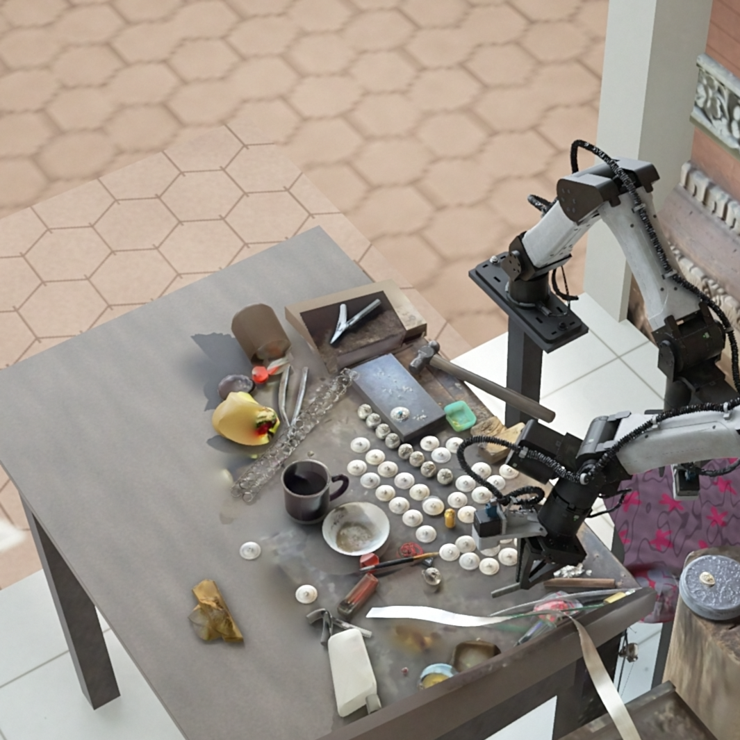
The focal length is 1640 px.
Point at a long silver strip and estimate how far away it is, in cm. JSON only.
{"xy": [606, 696], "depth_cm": 207.8}
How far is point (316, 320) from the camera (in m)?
2.52
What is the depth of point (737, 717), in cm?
243.6
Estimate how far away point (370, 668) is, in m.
2.14
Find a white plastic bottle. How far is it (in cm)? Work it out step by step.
Location: (354, 688)
Edges: (332, 678), (372, 669)
Span in pixels = √((372 − 332)² + (678 − 669)²) = 41 px
True span ≈ 5.2 cm
Distance from the camera = focal length × true span / span in pixels = 1640 × 5.2 / 41 = 208.0 cm
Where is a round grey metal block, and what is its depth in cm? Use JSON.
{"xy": [733, 590], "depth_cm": 242.6}
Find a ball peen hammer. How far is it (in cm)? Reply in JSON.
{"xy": [424, 353], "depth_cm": 249.8}
